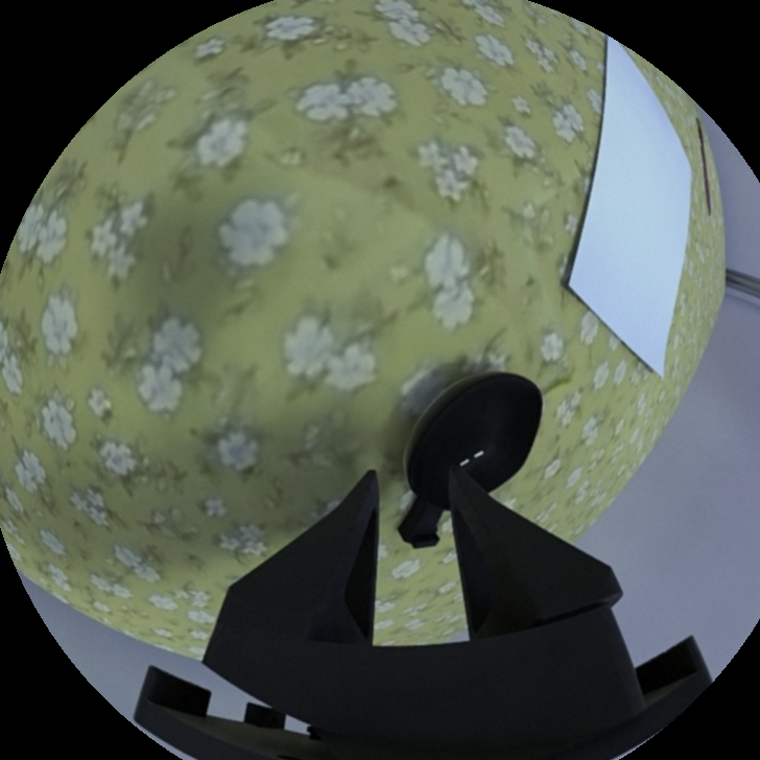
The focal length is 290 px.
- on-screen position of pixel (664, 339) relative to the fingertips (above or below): Above
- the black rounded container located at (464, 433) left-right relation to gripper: Right
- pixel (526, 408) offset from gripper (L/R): 0.057 metres right
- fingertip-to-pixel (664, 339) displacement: 0.265 metres right; 0.042 metres up; 0.122 metres forward
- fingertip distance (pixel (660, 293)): 0.273 metres
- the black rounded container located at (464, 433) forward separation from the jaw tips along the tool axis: 0.029 metres
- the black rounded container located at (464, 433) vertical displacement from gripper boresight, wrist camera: 0.002 metres up
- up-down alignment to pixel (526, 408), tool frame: 0.016 metres up
